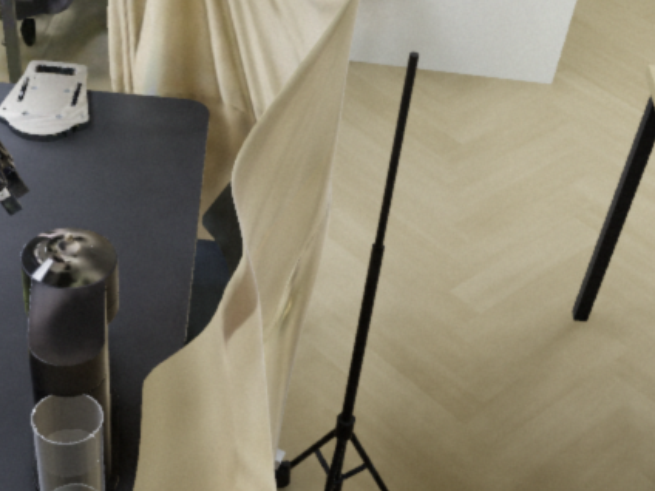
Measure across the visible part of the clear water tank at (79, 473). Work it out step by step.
Actual size: about 8.8 cm
Edges: (38, 478), (103, 471)
Size in pixels = sqrt((103 - 38)^2 + (478 - 471)^2) = 65 px
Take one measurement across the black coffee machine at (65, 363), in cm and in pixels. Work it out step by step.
Actual size: about 10.4 cm
Edges: (29, 366), (107, 361)
Size in pixels = sqrt((107 - 29)^2 + (366 - 361)^2) = 78 px
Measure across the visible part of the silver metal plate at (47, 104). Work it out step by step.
Actual size: about 17.2 cm
Edges: (3, 101), (86, 101)
Size in pixels = 86 - 3 = 83 px
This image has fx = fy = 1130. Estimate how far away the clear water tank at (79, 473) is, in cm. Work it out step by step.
Distance = focal length * actual size / size in pixels = 1130 * 8.8 / 65 = 153.0 cm
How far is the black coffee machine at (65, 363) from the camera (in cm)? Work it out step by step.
Distance = focal length * actual size / size in pixels = 1130 * 10.4 / 78 = 150.7 cm
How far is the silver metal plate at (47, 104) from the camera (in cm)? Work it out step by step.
Distance = focal length * actual size / size in pixels = 1130 * 17.2 / 83 = 234.2 cm
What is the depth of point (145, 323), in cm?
199.1
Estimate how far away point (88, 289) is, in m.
1.60
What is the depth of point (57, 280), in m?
1.60
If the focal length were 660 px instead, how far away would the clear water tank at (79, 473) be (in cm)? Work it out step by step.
Distance = focal length * actual size / size in pixels = 660 * 8.8 / 65 = 89.4 cm
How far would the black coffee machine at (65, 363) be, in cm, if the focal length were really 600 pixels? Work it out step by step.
Distance = focal length * actual size / size in pixels = 600 * 10.4 / 78 = 80.0 cm
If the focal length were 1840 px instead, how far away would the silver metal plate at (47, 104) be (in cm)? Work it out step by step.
Distance = focal length * actual size / size in pixels = 1840 * 17.2 / 83 = 381.3 cm
